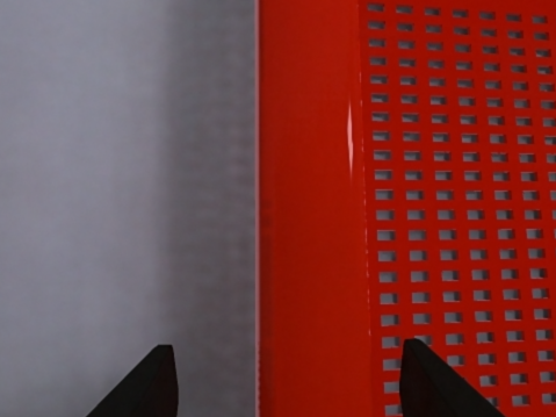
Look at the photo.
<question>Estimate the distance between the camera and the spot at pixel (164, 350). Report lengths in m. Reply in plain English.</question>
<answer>Approximately 0.103m.</answer>
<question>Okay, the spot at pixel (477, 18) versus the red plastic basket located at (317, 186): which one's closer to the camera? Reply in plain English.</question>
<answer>The red plastic basket located at (317, 186).</answer>
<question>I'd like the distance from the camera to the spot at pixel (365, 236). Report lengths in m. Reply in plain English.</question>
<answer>It's 0.091m away.</answer>
